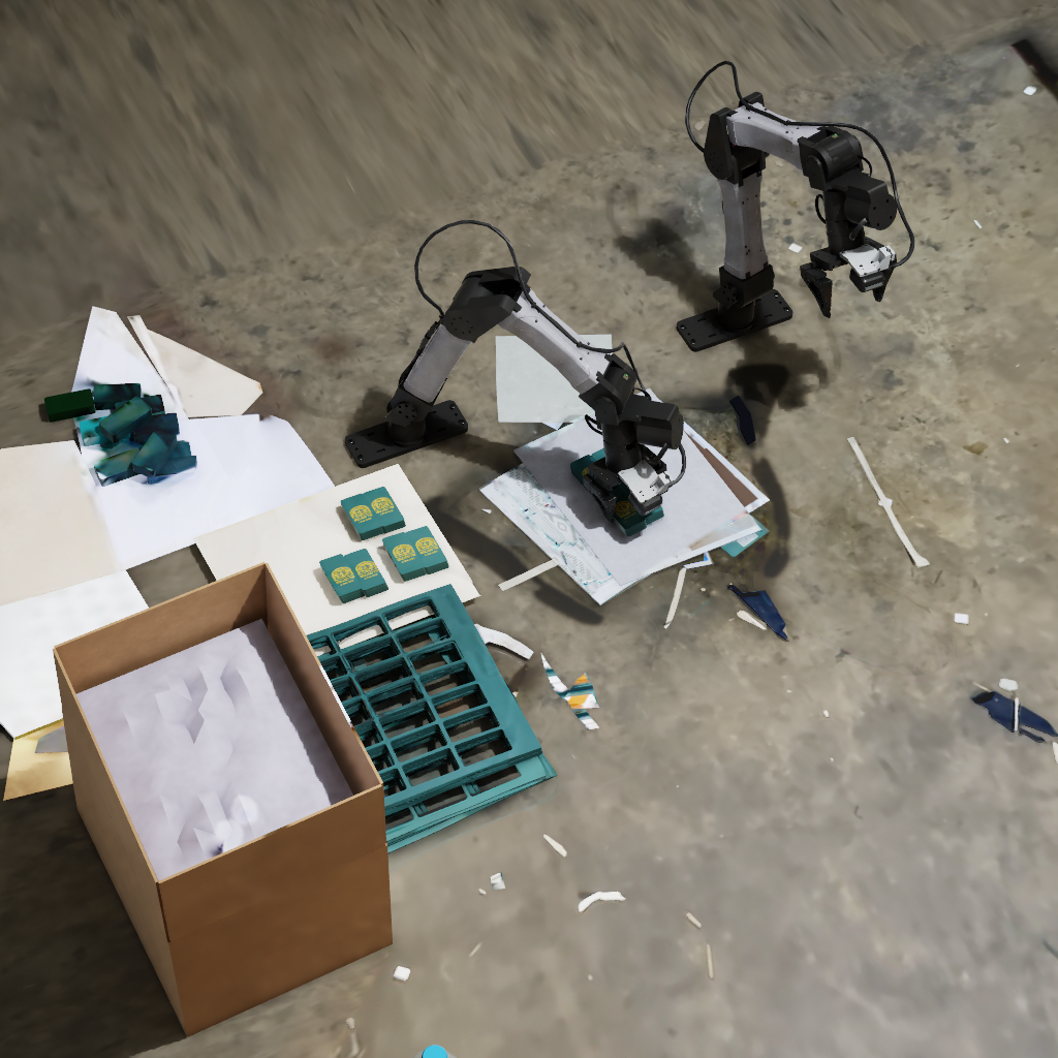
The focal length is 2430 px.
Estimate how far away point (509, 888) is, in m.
3.521
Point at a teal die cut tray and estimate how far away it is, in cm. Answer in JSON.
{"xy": [483, 672], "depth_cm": 369.7}
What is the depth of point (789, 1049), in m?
3.369
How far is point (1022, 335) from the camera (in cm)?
421.1
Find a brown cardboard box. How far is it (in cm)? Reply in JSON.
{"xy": [231, 954], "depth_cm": 325.9}
